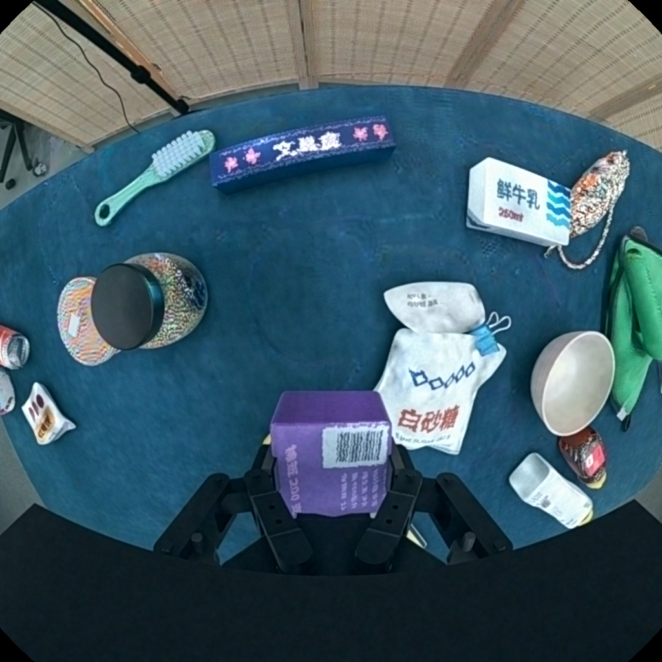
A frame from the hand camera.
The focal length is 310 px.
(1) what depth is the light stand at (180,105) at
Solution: 28.0 inches.
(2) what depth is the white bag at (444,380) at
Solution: 9.4 inches.
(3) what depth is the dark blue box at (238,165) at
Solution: 8.9 inches.
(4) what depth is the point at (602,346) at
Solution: 9.7 inches.
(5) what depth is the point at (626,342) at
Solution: 10.4 inches.
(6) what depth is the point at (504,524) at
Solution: 14.0 inches.
